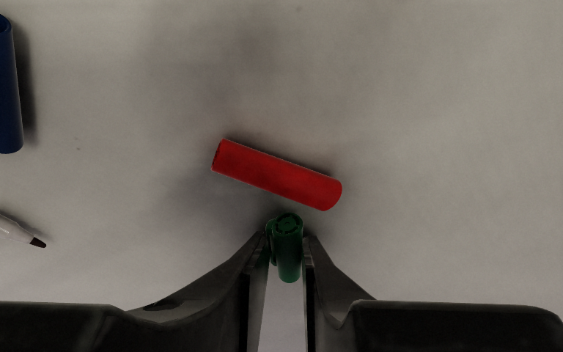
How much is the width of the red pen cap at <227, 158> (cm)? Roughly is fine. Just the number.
1
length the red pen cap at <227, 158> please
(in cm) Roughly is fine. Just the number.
4
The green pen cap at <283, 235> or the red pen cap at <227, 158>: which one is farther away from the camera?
green pen cap
